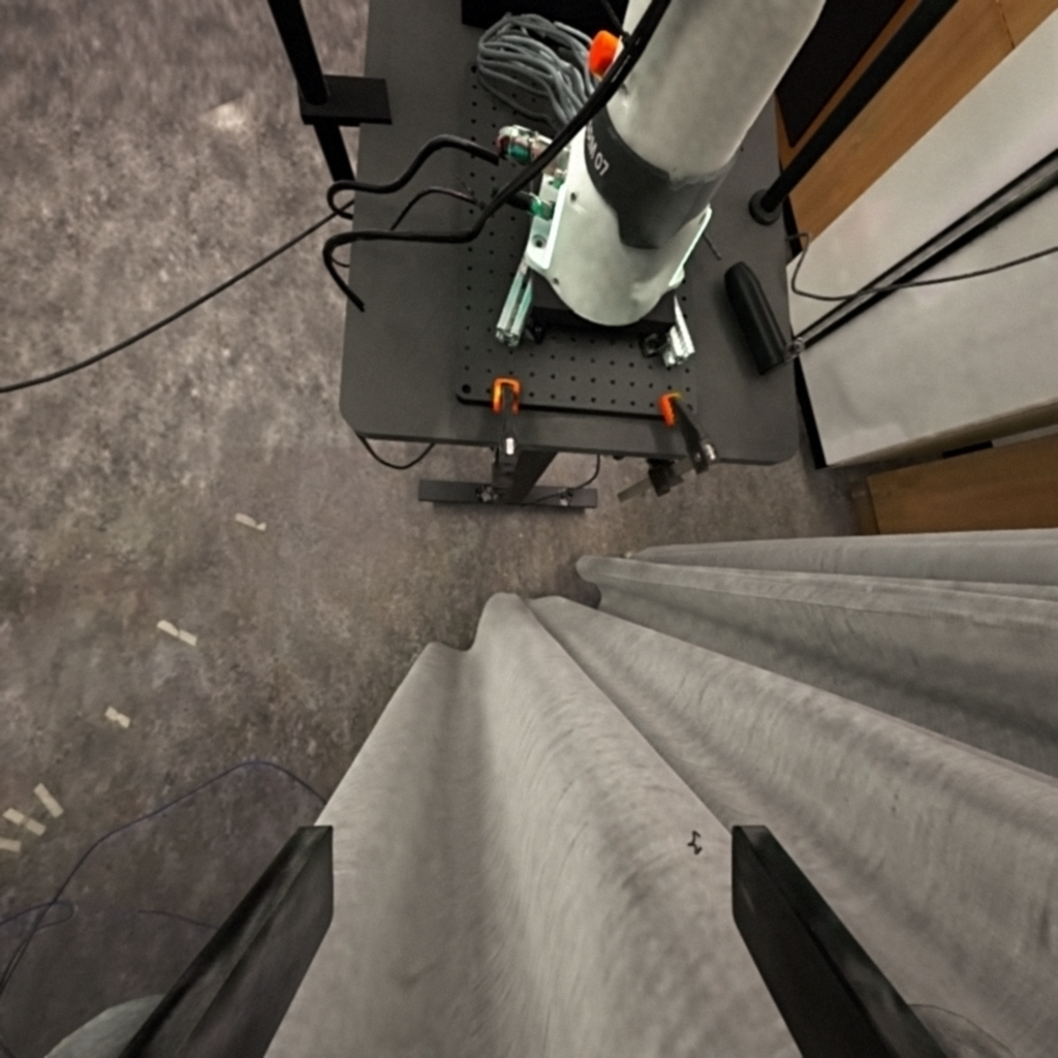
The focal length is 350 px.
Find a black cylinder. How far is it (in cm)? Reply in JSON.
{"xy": [767, 341], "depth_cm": 45.1}
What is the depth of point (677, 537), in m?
1.367
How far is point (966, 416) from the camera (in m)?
0.999
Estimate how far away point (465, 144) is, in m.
0.336
